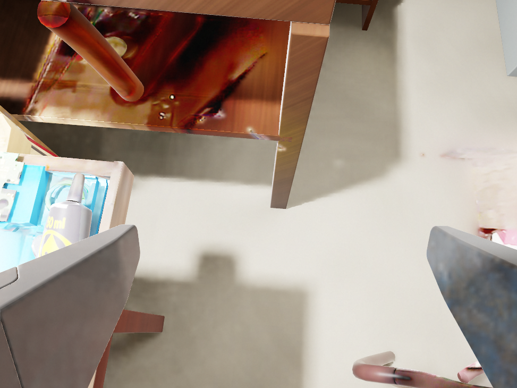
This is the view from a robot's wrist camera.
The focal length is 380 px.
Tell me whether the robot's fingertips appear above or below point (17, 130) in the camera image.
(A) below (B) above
A
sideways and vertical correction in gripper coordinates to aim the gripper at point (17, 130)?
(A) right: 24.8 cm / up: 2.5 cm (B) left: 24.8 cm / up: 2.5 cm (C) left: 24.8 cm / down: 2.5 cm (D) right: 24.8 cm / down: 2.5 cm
C
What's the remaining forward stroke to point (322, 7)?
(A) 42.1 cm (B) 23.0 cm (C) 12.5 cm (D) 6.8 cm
A
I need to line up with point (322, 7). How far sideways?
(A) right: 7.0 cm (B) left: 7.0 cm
A
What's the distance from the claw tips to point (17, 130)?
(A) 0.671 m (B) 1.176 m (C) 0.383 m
C
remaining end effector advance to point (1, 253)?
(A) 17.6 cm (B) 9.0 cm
A
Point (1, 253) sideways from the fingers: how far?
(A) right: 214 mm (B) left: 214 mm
B
